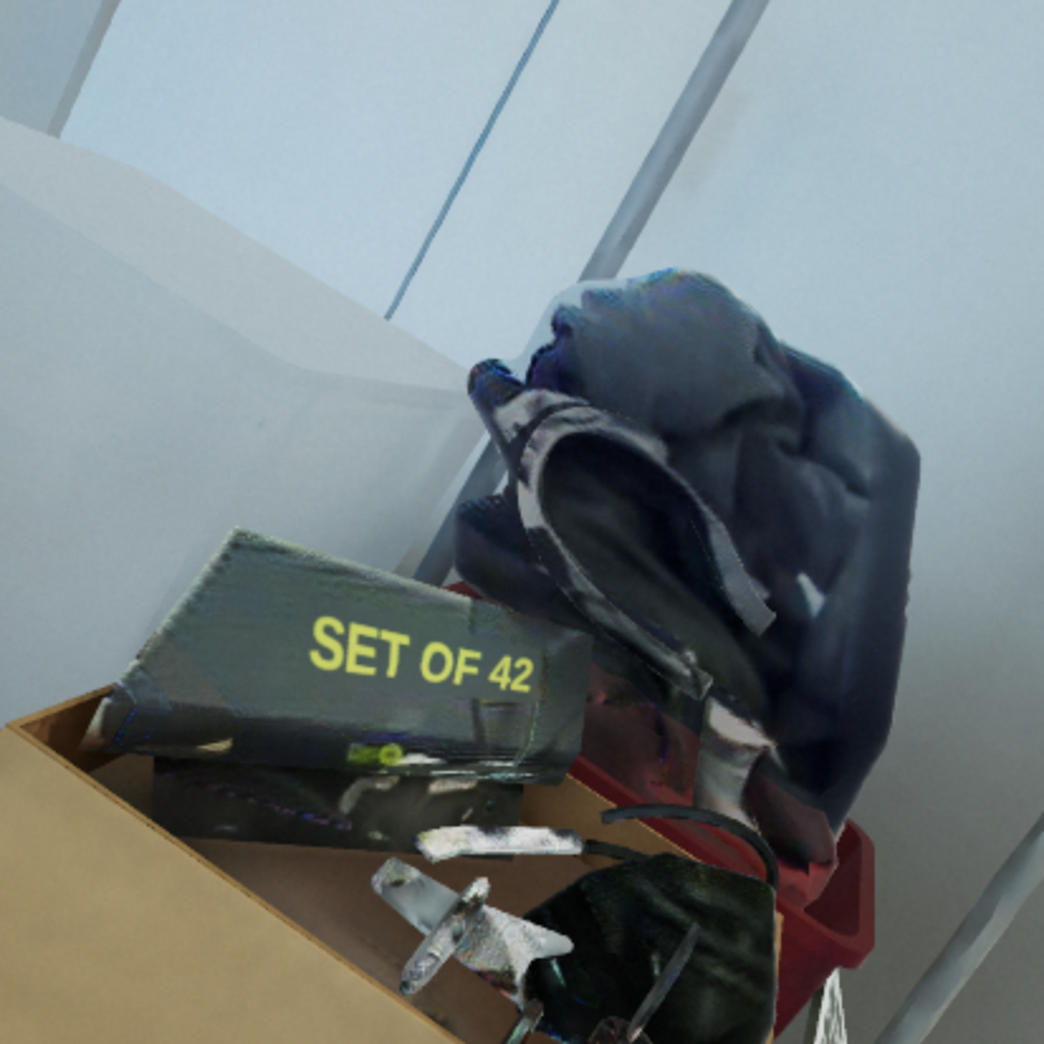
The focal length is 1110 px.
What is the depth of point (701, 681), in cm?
63.8
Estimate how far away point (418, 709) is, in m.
0.51
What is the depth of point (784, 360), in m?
0.69
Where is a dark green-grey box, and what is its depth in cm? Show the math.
Location: (380, 661)
Endpoints: (300, 846), (384, 571)
Apparent size = sqrt((384 - 300)**2 + (846 - 571)**2) = 288 px
Physical size ~ 14.1 cm
Depth = focal length * physical size / apparent size = 1110 * 14.1 / 288 = 54.3 cm
